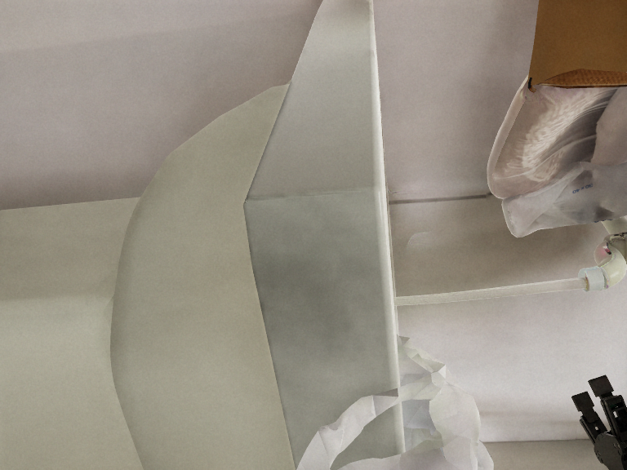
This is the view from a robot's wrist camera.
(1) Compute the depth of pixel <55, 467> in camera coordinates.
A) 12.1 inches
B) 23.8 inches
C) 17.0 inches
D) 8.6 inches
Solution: B)
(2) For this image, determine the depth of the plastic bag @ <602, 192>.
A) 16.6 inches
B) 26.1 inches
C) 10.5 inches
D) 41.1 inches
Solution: B)
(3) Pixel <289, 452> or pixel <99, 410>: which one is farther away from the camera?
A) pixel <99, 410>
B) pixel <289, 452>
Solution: A)
